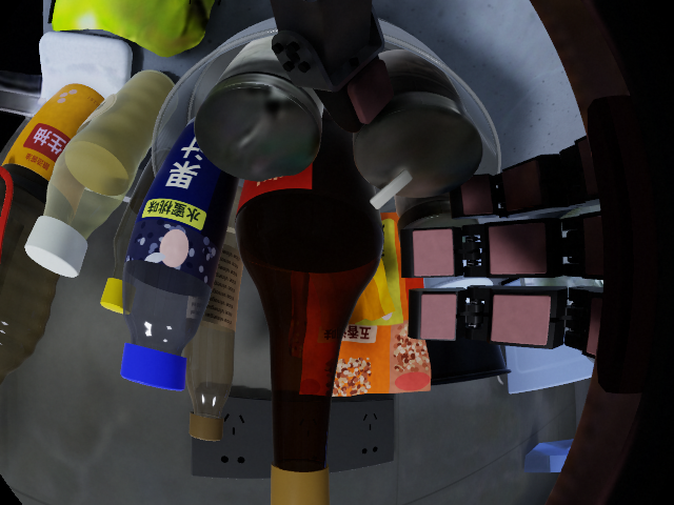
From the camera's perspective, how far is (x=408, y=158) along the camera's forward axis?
0.132 metres

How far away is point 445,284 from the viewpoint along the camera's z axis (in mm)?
342

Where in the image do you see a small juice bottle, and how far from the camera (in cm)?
(117,152), 12.1 cm

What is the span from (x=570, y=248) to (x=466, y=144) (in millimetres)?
73

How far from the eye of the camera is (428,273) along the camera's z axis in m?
0.135

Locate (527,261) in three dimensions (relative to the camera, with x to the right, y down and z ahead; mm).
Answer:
(89, 4, 109)

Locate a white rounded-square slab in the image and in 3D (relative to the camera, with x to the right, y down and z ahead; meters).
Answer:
(102, 74), at (-0.196, -0.150, 0.138)

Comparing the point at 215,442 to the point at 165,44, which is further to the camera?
the point at 215,442

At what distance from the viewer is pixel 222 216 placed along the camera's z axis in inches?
6.65

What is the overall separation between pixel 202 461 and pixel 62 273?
0.697 feet

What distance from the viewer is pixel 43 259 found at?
9.1cm

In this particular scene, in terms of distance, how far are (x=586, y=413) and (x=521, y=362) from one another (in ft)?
1.991

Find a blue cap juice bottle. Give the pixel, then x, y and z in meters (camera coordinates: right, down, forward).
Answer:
(167, 249), at (-0.091, -0.001, 0.131)

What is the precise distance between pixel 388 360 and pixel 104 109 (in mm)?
311

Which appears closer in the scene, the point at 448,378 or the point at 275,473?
the point at 275,473

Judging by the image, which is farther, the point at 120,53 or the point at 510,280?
the point at 510,280

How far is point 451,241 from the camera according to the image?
0.131 metres

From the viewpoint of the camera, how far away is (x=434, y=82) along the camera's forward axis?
0.386 feet

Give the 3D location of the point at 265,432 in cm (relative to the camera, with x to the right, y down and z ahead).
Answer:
(-7.4, 18.8, 24.1)

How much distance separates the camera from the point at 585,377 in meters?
0.317
